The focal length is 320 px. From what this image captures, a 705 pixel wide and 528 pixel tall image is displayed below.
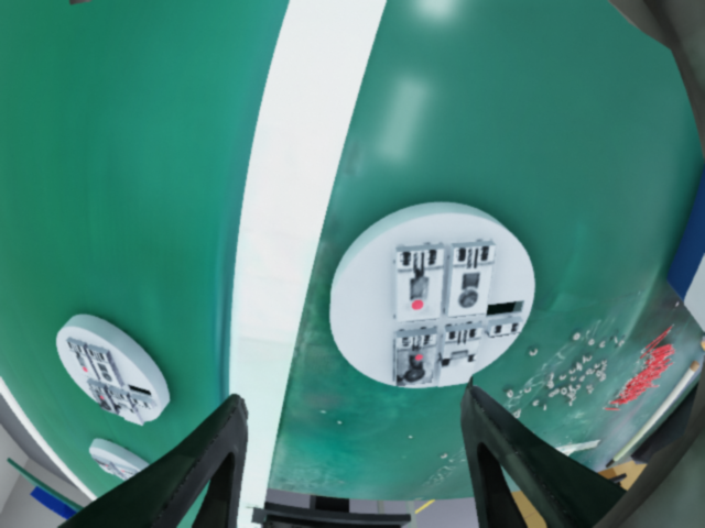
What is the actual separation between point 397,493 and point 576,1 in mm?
435

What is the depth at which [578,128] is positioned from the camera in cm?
11.8

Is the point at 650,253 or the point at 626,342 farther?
the point at 626,342

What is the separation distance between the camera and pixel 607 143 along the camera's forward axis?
120mm

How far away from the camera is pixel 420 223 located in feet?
0.41

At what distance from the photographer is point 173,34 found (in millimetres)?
100

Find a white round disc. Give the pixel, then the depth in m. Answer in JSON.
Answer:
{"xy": [383, 305], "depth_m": 0.143}

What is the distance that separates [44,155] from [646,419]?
27.73 inches

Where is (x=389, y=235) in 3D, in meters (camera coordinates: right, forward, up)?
(0.015, 0.127, 0.011)

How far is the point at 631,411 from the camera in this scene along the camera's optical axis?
25.3cm

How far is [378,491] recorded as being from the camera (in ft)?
0.91

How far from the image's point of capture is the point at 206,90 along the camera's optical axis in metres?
0.12

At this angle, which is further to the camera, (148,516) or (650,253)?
(650,253)

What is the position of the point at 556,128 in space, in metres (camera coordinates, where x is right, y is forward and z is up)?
(0.097, 0.119, 0.065)

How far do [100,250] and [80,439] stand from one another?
1.215 ft

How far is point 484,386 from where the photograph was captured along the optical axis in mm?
197

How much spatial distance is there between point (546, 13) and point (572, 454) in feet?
1.48

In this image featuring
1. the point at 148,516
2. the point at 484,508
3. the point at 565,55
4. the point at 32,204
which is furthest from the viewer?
the point at 32,204
